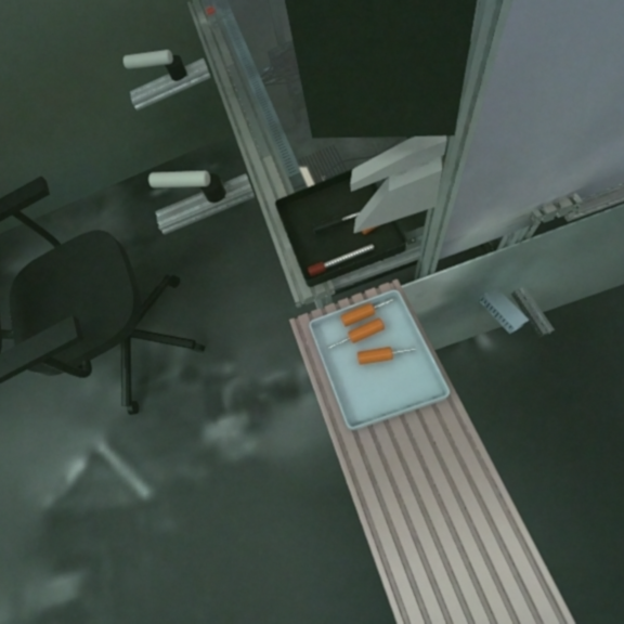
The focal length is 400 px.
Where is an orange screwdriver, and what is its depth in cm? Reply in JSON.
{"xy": [365, 359], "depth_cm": 75.6}
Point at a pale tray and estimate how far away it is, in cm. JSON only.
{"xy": [365, 393], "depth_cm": 75.5}
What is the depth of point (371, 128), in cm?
39.8
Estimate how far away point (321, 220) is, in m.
0.920
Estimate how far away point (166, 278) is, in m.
1.801
